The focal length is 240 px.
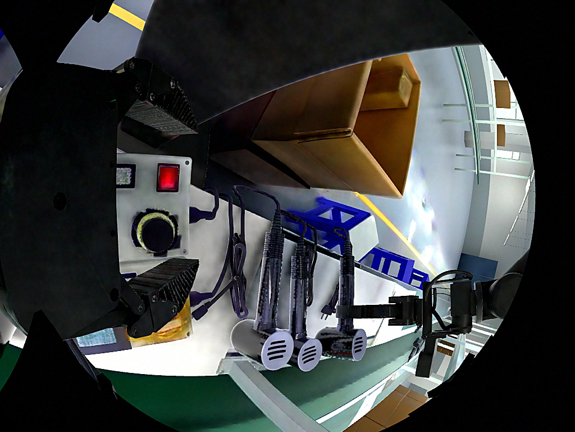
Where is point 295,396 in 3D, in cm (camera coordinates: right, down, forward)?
(2.4, 56.2, 59.1)

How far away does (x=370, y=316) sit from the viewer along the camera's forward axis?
0.397m

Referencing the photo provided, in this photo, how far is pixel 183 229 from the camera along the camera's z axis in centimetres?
24.5

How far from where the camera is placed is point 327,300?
57.9 cm

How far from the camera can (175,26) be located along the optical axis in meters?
0.136

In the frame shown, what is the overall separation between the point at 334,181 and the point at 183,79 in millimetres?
622

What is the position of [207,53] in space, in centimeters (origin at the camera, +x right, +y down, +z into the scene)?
(-7.1, -14.4, 16.8)

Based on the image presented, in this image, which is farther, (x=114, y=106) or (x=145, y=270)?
(x=145, y=270)

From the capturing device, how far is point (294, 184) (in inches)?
37.89

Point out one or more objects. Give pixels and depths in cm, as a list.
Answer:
- dark cable (197, 314): 30.8 cm

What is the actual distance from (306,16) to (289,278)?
17.35 inches

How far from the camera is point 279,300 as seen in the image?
46.3 centimetres

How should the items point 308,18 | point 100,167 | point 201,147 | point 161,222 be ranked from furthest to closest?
point 201,147 → point 161,222 → point 308,18 → point 100,167

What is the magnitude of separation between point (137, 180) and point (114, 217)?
0.163 metres

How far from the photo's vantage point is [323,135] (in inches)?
19.73

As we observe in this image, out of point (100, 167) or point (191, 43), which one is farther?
point (191, 43)

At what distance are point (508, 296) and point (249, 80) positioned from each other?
0.443 meters

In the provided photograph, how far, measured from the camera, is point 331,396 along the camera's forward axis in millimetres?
767
